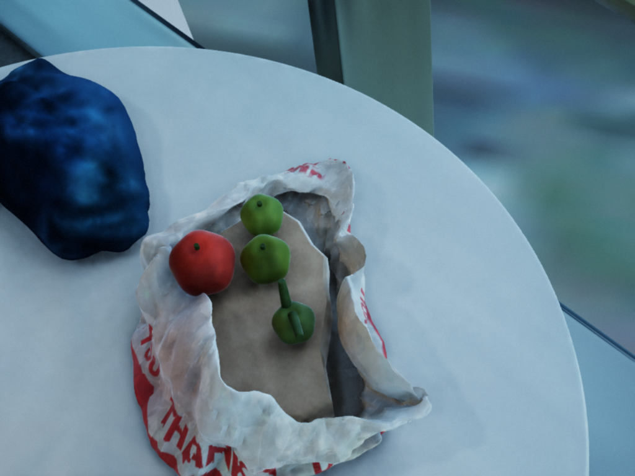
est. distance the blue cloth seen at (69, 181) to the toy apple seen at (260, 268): 0.9ft.
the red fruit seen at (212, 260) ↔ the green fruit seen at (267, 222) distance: 0.3ft.
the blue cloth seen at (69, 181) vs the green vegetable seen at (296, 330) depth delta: 0.6ft.
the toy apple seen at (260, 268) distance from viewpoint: 4.3ft.
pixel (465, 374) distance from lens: 4.4ft.
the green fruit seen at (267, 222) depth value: 4.4ft.
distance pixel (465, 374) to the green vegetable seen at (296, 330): 0.6ft.
